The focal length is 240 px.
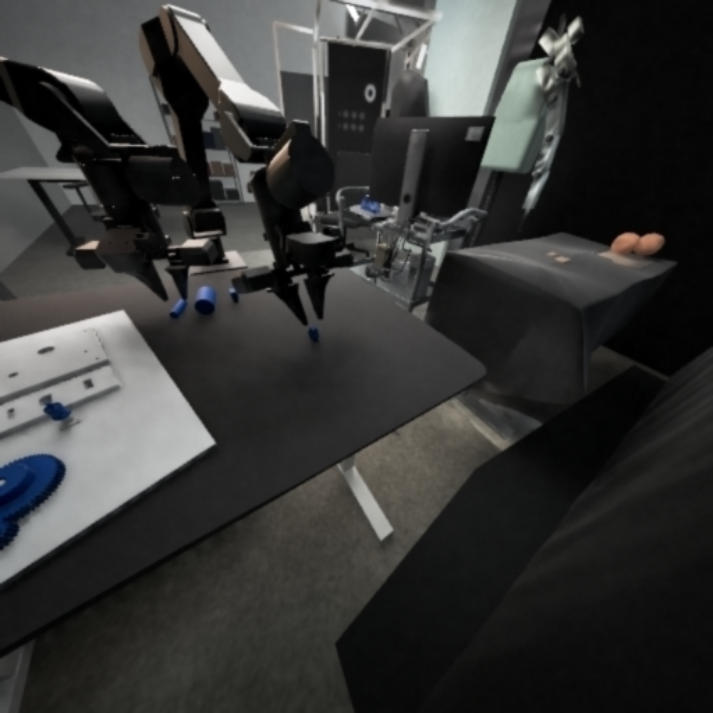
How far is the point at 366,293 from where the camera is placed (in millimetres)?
583

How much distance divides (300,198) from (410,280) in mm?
1165

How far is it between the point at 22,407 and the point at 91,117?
34.4cm

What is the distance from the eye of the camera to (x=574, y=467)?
1.155 m

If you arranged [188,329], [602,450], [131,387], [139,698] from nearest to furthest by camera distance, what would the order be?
[131,387], [188,329], [139,698], [602,450]

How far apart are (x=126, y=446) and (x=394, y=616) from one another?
945 mm

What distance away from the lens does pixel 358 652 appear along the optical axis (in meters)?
0.682

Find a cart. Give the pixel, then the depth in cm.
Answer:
(456, 231), 118.5 cm

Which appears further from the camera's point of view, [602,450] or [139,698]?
[602,450]

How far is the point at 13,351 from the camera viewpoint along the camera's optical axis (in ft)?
1.093

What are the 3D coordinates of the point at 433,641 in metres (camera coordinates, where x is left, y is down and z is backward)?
(-0.233, 0.857, -0.707)

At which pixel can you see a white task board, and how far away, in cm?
(112,440), 25.6 cm

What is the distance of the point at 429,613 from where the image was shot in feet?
2.460

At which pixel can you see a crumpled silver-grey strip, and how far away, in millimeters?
[536, 173], 1406 millimeters

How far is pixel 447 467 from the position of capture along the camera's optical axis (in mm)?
1123

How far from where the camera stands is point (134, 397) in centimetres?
29.9

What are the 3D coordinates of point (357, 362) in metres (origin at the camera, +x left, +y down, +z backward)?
(-0.001, 0.010, -0.388)

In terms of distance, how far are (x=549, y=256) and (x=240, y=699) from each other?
1.974 metres

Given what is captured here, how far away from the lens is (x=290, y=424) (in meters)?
0.294

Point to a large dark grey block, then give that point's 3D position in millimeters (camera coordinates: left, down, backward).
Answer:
(497, 322), at (-582, -140, -967)

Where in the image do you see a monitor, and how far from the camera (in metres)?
(443, 166), 0.994 metres

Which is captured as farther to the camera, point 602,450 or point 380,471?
point 602,450
